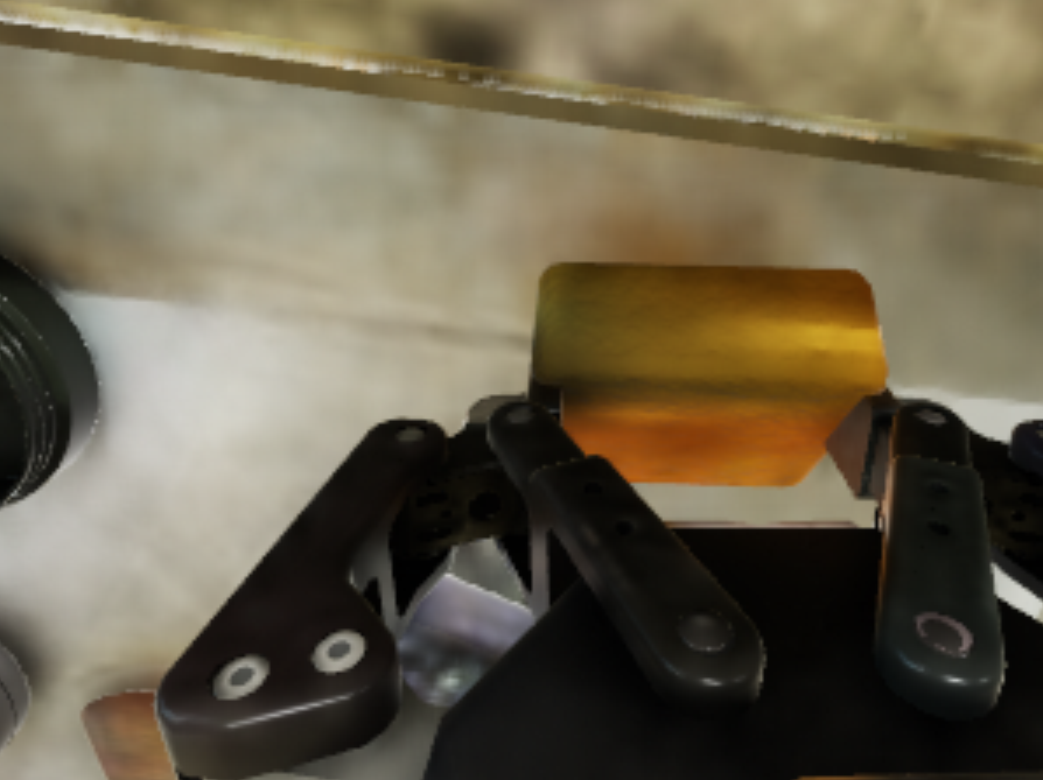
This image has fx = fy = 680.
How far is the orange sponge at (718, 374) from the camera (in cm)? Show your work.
Physical size ≈ 6.8 cm
Edges: (532, 370), (885, 379)
Size in pixels = √((885 − 532)² + (379 − 370)²) = 353 px
Distance = focal length × physical size / size in pixels = 680 × 6.8 / 353 = 13.1 cm
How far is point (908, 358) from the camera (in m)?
0.229
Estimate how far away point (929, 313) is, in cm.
22.3
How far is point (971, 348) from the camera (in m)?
0.227
